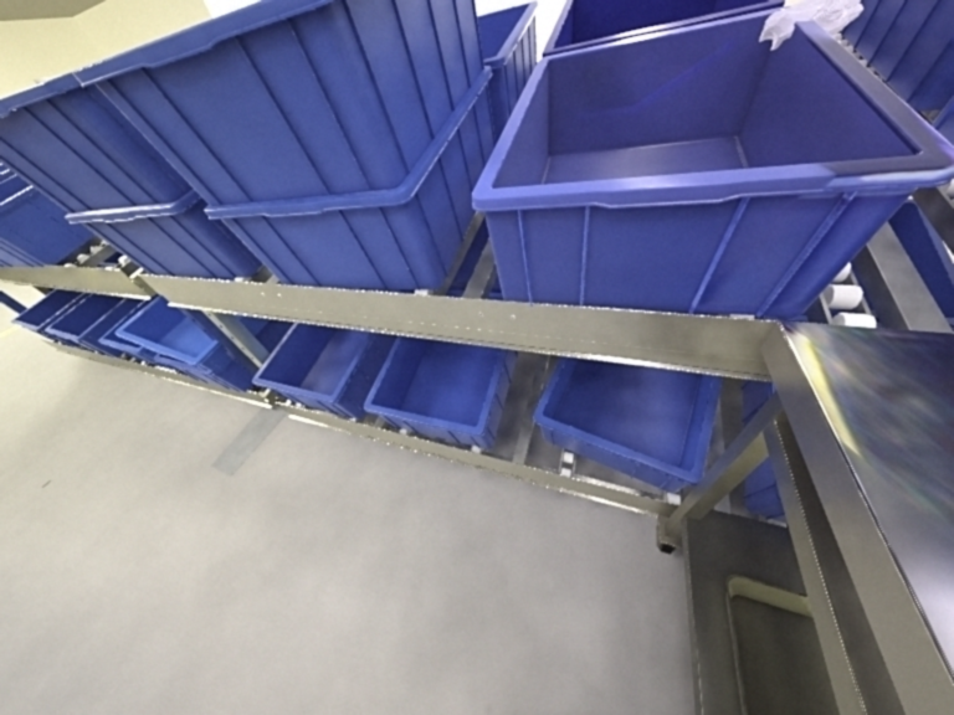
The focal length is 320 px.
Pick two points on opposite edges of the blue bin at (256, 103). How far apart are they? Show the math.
Real span ≈ 48.9 cm
Edge pixels: (123, 114), (475, 80)
Apparent span = √((475 - 123)² + (114 - 80)²) = 354 px
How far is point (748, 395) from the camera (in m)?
0.82
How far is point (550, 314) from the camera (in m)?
0.45
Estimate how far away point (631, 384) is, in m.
0.94
